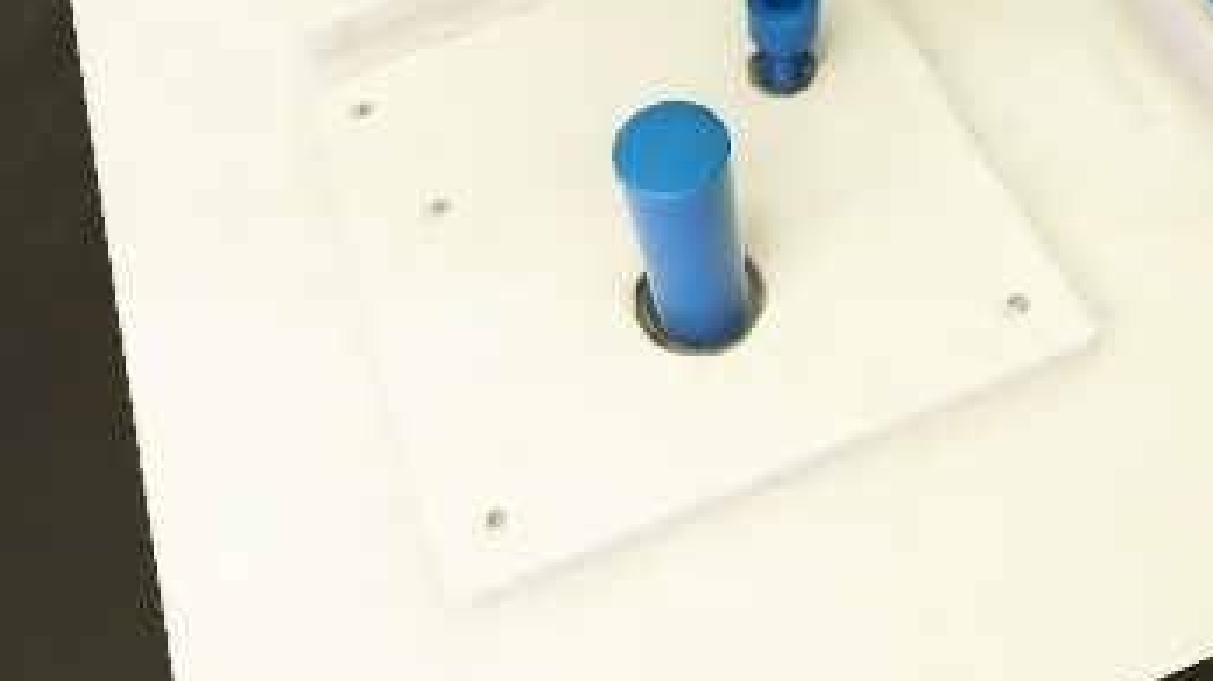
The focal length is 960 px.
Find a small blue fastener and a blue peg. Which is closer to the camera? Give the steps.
Small blue fastener: pixel (770, 8), depth ≈ 16.7 cm
Blue peg: pixel (697, 260), depth ≈ 13.7 cm
Depths: 13.7 < 16.7
Closer: blue peg
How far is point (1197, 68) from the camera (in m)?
0.17
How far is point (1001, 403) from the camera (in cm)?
15.7
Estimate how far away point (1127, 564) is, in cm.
14.5
